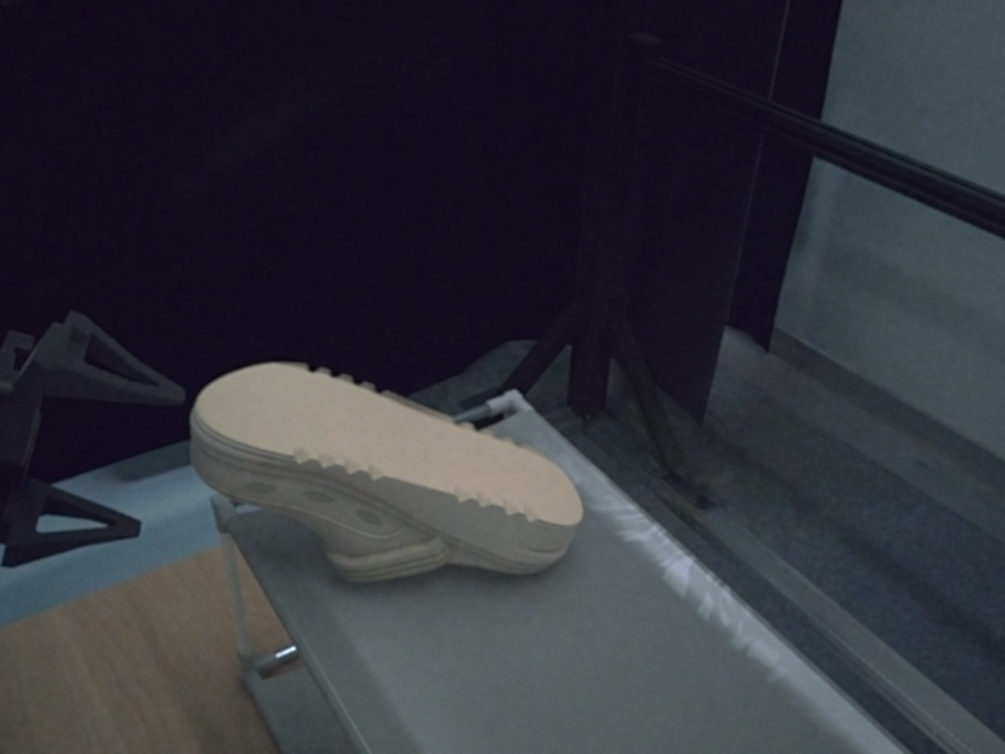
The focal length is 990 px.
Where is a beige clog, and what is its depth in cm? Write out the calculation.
Pixel: (516, 519)
Endpoints: (190, 418), (558, 558)
Span in the image = sqrt((558 - 190)**2 + (558 - 418)**2) = 394 px
True span ~ 25.2 cm
Distance from the camera = focal length * true span / span in the image = 990 * 25.2 / 394 = 63.3 cm
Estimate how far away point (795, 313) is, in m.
2.360
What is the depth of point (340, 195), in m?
1.867
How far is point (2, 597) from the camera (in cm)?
164.0
